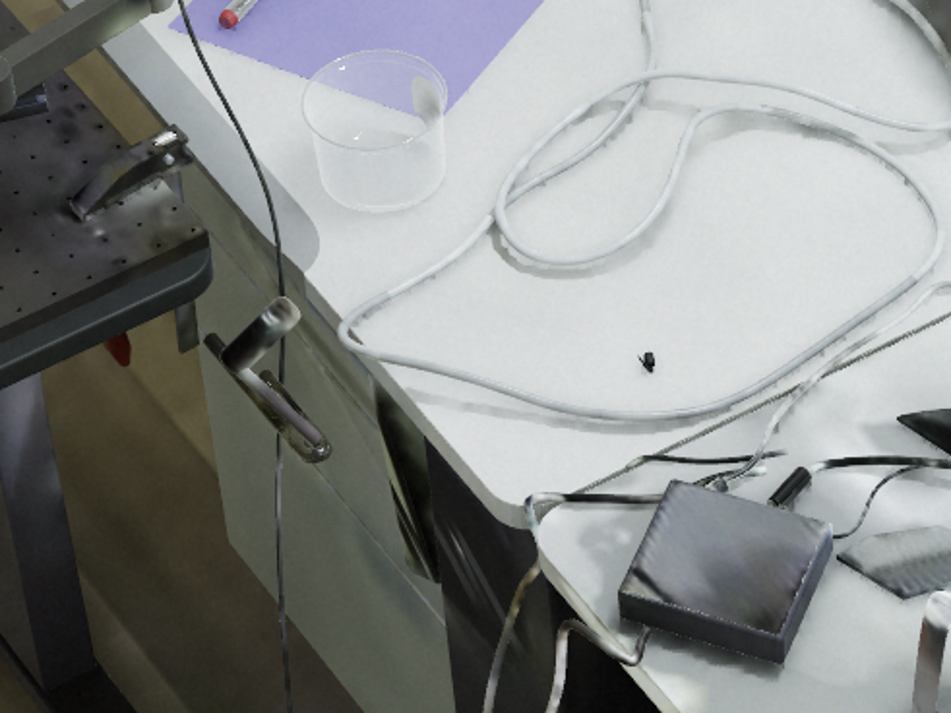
### If I'm looking through this camera, how far away is the clear container located at (x=399, y=150)?
Estimated at 3.69 m.

### Looking at the clear container located at (x=399, y=150), how wide is it?
0.10 m, roughly.

